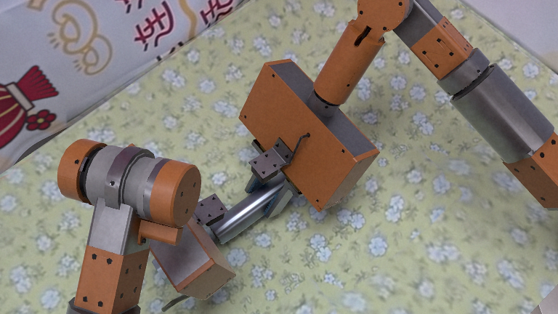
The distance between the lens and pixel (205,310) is 634mm.
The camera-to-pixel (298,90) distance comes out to 569mm.
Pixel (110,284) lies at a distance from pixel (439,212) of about 455mm.
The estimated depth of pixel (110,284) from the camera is 355mm.
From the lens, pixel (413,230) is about 665mm away.
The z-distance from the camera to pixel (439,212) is 673mm.
